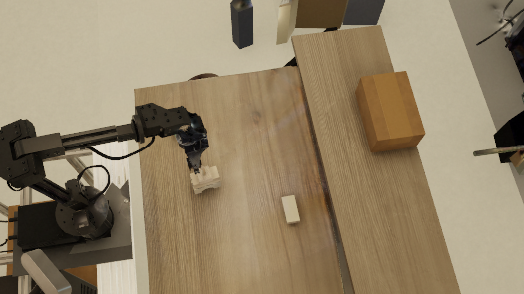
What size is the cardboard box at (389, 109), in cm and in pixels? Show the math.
Physical span ≈ 16.1 cm
Opposite edges: (380, 73), (400, 149)
Apparent span = √((400 - 380)² + (149 - 73)²) = 79 px
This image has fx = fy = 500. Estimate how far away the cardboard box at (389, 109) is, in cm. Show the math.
Distance = focal length × physical span / apparent span = 500 × 16.1 / 79 = 101.9 cm
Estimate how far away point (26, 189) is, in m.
1.151
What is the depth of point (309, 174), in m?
1.159
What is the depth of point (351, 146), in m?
1.044
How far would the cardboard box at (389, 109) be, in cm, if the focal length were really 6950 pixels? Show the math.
Distance = focal length × physical span / apparent span = 6950 × 16.1 / 79 = 1416.4 cm
